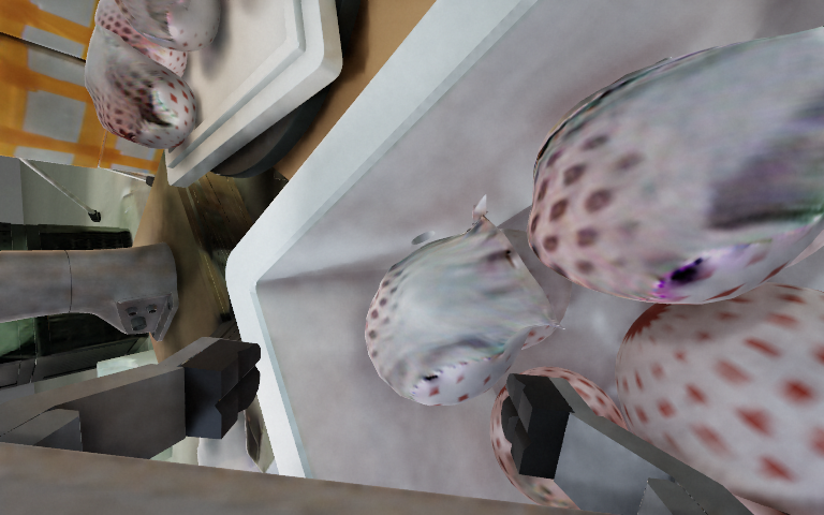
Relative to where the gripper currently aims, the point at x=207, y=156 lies 229mm to the left and 102mm up.
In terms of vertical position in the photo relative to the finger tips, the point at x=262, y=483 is further down.
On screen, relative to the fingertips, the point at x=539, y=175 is higher.
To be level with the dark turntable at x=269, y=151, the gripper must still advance 237mm.
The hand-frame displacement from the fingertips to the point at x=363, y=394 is 13mm to the left, 30mm down and 35mm forward.
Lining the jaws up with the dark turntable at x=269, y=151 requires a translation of 140mm to the left and 101mm up.
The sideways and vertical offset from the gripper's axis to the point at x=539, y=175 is 45mm to the right and 58mm up.
